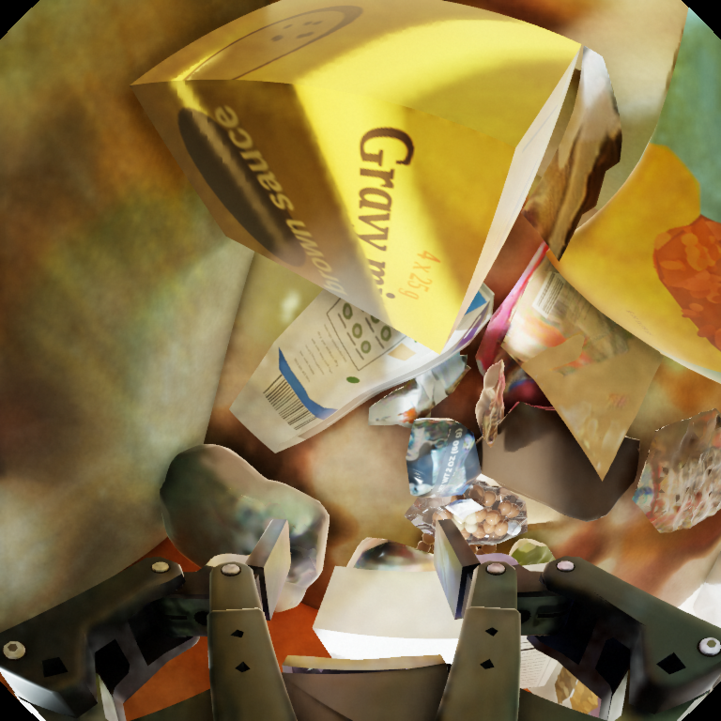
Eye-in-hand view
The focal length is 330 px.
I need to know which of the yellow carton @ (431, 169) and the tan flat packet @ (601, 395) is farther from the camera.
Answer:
tan flat packet
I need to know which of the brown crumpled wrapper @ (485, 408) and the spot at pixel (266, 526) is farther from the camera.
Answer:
spot at pixel (266, 526)
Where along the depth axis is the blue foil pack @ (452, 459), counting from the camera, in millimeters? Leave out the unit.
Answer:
173
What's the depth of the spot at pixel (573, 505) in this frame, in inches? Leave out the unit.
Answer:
7.0
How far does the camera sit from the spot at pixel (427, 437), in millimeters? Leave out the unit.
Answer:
172
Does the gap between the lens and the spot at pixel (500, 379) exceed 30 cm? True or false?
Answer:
false
